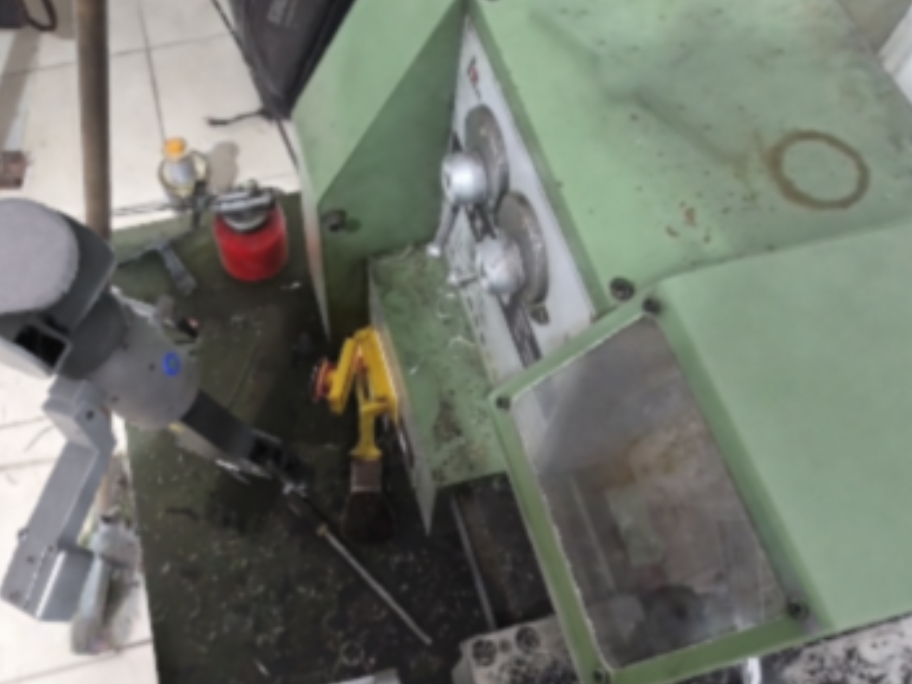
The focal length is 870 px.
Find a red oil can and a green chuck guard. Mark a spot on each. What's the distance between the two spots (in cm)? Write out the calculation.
Red oil can: pixel (253, 209), depth ≈ 74.9 cm
Green chuck guard: pixel (897, 464), depth ≈ 28.9 cm
Gap across the image ≈ 30.4 cm
Depth gap = 74.9 - 28.9 = 46.0 cm
Straight-line distance = √(gap across the image² + depth gap²) = √(30.4² + 46.0²) = 55.1 cm
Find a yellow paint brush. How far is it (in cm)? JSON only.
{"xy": [370, 521], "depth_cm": 69.9}
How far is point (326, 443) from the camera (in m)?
0.742
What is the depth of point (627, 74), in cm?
40.8
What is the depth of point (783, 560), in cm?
27.8
